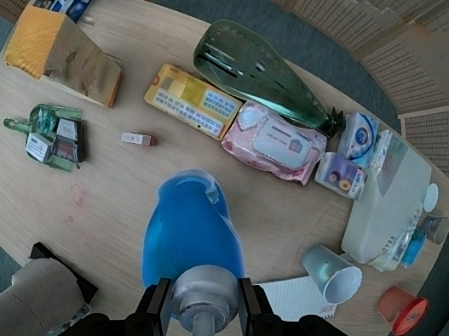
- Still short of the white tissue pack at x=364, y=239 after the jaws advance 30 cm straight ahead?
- no
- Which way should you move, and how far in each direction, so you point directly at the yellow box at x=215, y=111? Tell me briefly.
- Go 2 cm to the right and 15 cm up.
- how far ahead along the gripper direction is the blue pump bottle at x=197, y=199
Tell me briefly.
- Approx. 3 cm.
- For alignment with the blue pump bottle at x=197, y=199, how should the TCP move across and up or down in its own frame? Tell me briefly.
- Move 1 cm to the left and 5 cm up.
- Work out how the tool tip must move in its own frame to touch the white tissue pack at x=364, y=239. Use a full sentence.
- You'd move 28 cm to the right, 8 cm down and 20 cm forward.
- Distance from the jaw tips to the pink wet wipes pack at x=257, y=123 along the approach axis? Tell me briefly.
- The pink wet wipes pack at x=257, y=123 is 24 cm ahead.
